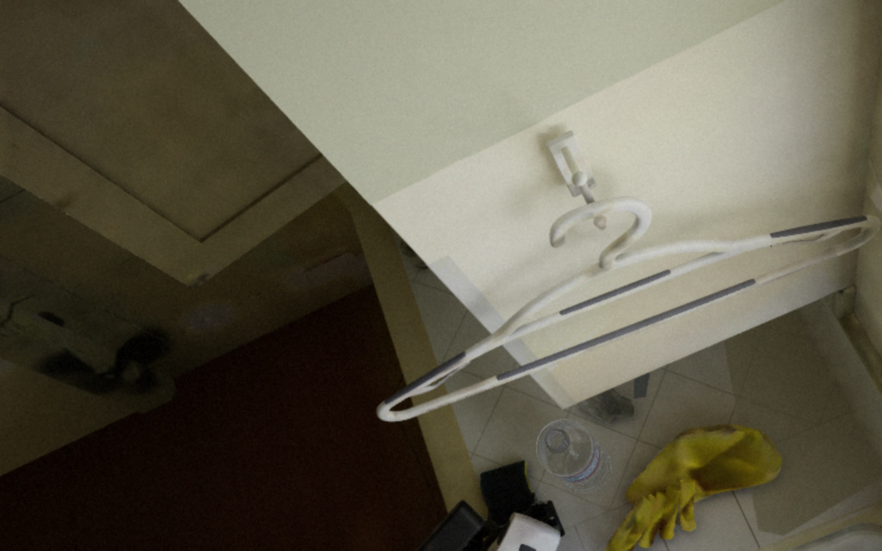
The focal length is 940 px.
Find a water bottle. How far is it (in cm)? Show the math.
Position in the image: (594, 460)
Edge pixels: (554, 475), (593, 437)
Size in pixels = √((593 − 554)² + (475 − 437)²) = 54 px
Physical size ≈ 6.9 cm
Distance = focal length × physical size / size in pixels = 940 × 6.9 / 54 = 120.1 cm
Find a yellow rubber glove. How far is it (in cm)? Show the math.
Position in the image: (756, 455)
Edge pixels: (623, 520), (763, 432)
Size in pixels = √((763 − 623)² + (520 − 432)²) = 165 px
Physical size ≈ 21.2 cm
Distance = focal length × physical size / size in pixels = 940 × 21.2 / 165 = 120.8 cm
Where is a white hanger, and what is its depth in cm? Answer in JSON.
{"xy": [632, 204], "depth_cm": 60.1}
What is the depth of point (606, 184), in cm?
64.2
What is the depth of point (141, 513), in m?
2.64
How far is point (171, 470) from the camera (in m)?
2.66
